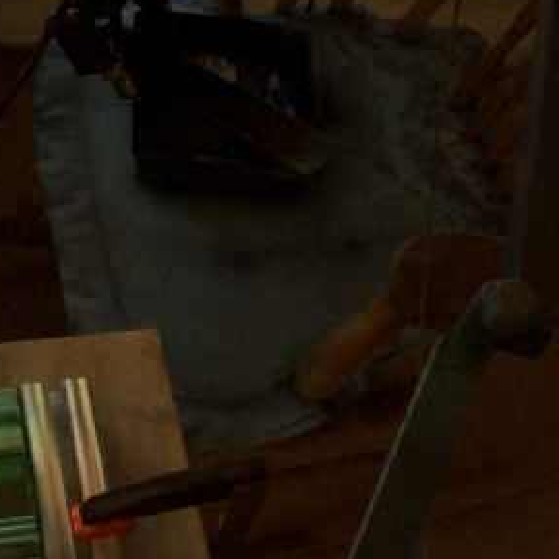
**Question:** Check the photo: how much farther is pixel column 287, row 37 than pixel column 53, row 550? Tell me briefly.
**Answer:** Approximately 58 cm.

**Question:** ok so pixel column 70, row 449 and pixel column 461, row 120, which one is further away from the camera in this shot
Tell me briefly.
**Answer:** My answer is pixel column 461, row 120.

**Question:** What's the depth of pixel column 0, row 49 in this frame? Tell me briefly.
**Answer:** About 185 cm.

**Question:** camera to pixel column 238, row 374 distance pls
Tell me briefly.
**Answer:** Pixel column 238, row 374 sits about 111 cm away.

